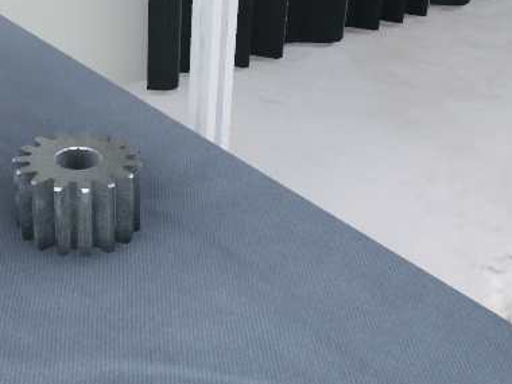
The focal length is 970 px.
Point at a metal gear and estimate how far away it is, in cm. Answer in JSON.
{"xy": [88, 182], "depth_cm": 30.3}
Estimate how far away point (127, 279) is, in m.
0.303
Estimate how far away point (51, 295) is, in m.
0.295
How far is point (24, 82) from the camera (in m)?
0.427
